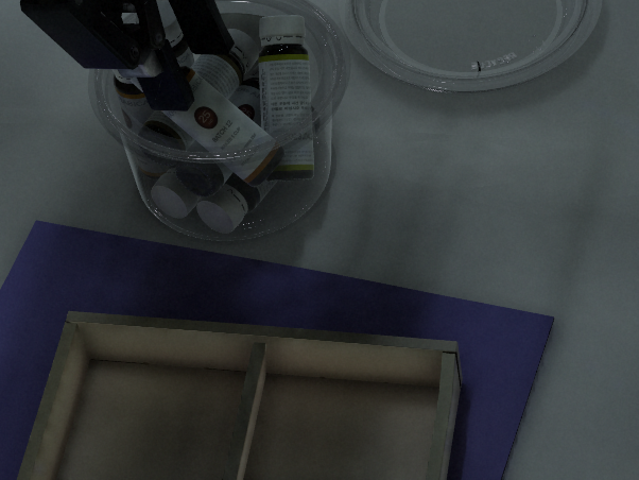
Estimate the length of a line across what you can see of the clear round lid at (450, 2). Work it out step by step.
Physical size ~ 13.3 cm
Endpoints: (338, 2), (601, 2)
Size in the image = 601 - 338 = 263 px
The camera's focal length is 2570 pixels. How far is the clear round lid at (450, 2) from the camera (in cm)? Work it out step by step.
Distance from the camera = focal length * physical size / size in the image = 2570 * 13.3 / 263 = 130.0 cm
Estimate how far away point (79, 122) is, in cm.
129.6
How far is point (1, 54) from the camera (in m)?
1.336
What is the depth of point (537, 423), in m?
1.139
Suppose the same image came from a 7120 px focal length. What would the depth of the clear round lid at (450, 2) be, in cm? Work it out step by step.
Distance from the camera = focal length * physical size / size in the image = 7120 * 13.3 / 263 = 360.1 cm
